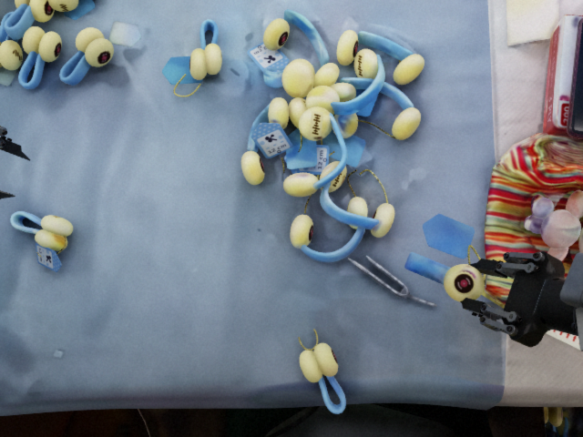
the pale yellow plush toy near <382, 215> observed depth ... 31.2 inches
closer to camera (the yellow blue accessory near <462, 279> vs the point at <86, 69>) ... the yellow blue accessory near <462, 279>
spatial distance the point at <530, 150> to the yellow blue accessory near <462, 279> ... 9.2 inches
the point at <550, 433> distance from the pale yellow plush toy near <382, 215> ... 23.3 inches
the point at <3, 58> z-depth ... 34.5 inches
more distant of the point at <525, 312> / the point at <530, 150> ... the point at <530, 150>
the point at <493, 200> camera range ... 32.2 inches
